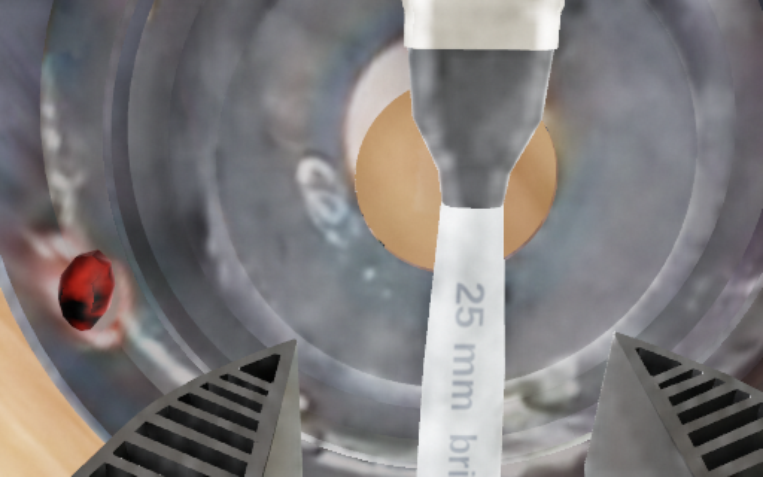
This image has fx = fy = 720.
end effector tip to the paintbrush at x=507, y=43 distance (m) ... 0.050
the surface at x=258, y=111 L-R distance from jaws (m; use signs: + is right) ... -0.029
TCP lateral offset to the surface at x=333, y=355 (m; positive means right) ... -0.018
delta to the surface at x=434, y=315 (gripper frame) (m; count right and down and forward as positive) ... 0.000, -0.001, 0.021
Gripper-view vertical move to the surface at x=258, y=111 ... up
end effector to the surface at x=258, y=111 axial (m) ... 0.042
